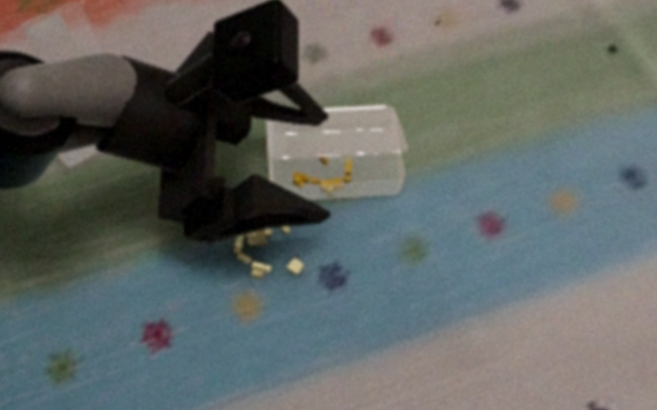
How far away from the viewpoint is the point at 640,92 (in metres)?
0.614

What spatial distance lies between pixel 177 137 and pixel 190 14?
0.801ft

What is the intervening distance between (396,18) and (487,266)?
0.241m

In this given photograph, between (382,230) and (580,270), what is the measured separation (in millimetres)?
138

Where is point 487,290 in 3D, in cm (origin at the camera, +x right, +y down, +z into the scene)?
(10.7, 5.7, 51.3)

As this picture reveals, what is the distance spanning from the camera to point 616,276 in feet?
1.711

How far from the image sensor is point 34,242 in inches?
20.58

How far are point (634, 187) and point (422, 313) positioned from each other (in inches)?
7.60

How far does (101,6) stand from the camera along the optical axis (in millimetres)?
648

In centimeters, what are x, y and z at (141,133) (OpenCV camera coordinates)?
(-10.3, -3.9, 42.7)

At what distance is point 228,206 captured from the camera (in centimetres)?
44.6

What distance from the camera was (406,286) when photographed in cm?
51.3

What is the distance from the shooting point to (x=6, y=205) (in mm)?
539

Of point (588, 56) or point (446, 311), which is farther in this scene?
point (588, 56)

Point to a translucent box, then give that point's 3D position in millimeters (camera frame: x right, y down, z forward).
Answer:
(382, 165), at (40, -29, 566)

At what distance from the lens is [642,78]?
623 millimetres
